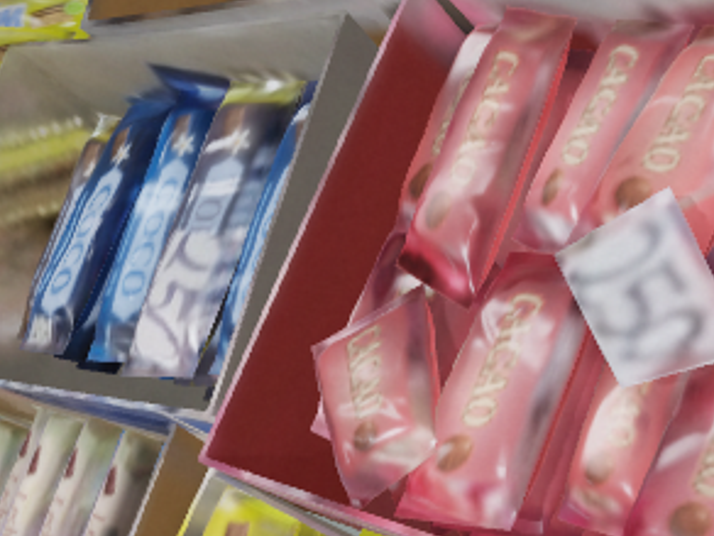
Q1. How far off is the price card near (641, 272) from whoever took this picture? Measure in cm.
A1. 29

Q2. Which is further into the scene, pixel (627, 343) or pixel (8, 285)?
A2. pixel (8, 285)

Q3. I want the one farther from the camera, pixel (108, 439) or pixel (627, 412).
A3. pixel (108, 439)

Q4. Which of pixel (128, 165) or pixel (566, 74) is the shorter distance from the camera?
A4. pixel (566, 74)

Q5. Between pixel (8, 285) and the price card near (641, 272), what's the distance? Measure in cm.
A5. 30

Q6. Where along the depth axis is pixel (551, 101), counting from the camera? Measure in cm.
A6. 36

